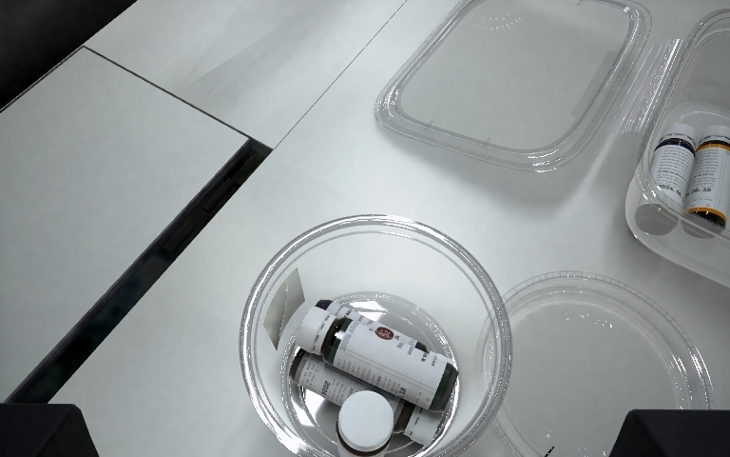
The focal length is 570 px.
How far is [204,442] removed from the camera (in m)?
0.289

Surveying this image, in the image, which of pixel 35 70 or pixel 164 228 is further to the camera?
pixel 35 70

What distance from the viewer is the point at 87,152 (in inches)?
14.65

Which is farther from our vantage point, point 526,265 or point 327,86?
point 327,86

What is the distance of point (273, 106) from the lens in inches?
15.65

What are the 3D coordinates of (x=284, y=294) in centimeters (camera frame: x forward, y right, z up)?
(27.8, -3.9, -3.2)

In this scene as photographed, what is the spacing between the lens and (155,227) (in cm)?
34.7

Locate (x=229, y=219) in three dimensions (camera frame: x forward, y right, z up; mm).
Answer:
(352, -84, 6)

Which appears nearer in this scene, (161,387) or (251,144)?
(161,387)

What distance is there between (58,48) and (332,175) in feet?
0.816

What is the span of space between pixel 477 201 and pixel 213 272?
0.169 meters

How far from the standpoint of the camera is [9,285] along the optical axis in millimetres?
325

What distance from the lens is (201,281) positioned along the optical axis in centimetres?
33.1

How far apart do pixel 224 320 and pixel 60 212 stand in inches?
5.01

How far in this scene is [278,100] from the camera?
40.0 centimetres

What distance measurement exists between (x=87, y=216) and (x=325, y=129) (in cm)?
16.0

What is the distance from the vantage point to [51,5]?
1.369ft
